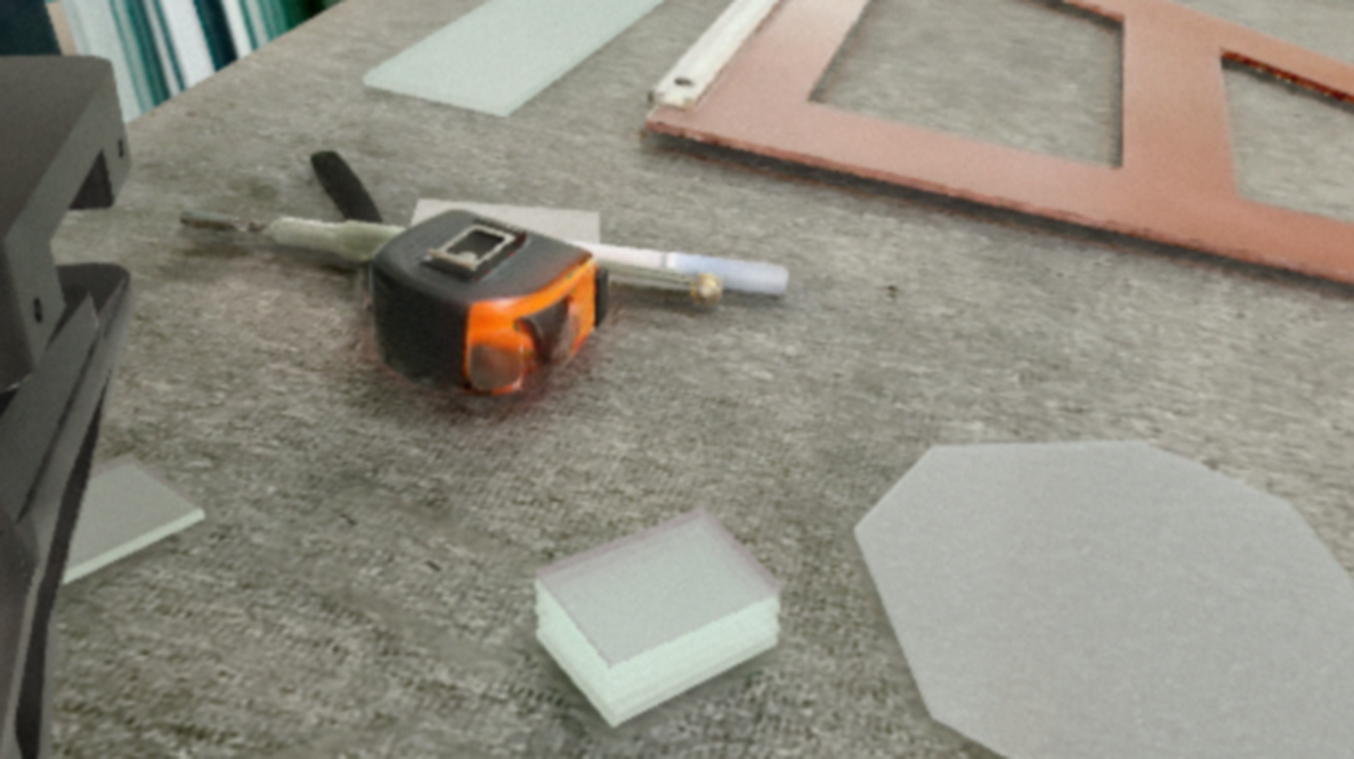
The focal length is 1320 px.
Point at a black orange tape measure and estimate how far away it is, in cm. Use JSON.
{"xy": [455, 295], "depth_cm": 40.1}
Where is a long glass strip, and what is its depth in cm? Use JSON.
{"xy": [505, 49], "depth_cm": 65.7}
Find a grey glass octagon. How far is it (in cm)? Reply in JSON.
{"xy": [1071, 609], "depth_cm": 36.3}
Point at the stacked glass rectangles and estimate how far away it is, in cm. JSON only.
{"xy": [699, 566], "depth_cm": 33.6}
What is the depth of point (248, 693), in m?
0.310
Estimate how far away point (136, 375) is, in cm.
40.7
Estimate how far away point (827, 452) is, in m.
0.416
